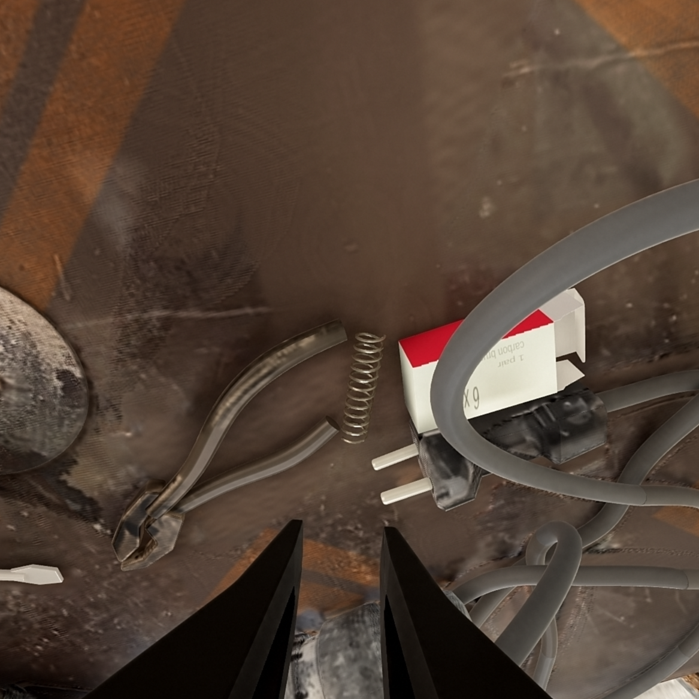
[request] fingers to the pliers at pixel (164, 520) how far
(Unit: centimetres) A rough figure will do. Answer in a sentence.
[reply] Measured at the fingertips, my distance to the pliers at pixel (164, 520) is 10 centimeters.
[request] Which way, and how far, should the hand shift sideways to be centered on the grey power cord at pixel (468, 450) in centimetres? A rough figure will do. Answer in a sentence.
[reply] Measured sideways from the fingers, the position of the grey power cord at pixel (468, 450) is 4 centimeters right.
[request] From the tips of the fingers, how far forward along the approach axis is the flat screwdriver at pixel (54, 577) in centimetres? A rough figure will do. Answer in a sentence.
[reply] The forward distance from the fingertips along the gripper's axis to the flat screwdriver at pixel (54, 577) is 6 centimeters.
[request] The point at (17, 692) and the coil spring at pixel (348, 423), which one is more close to the robot fingers? Answer in a sentence.
[reply] Checking the point at (17, 692) against the coil spring at pixel (348, 423), the one nearer my gripper is the coil spring at pixel (348, 423).
